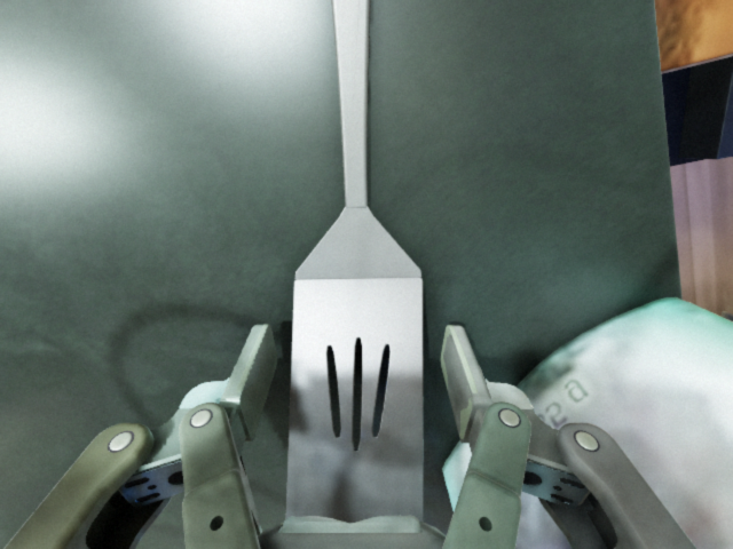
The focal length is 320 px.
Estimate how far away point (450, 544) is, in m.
0.061
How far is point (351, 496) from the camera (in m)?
0.122
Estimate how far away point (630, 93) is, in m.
0.113
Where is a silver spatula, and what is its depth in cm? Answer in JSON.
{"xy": [329, 286], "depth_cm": 13.5}
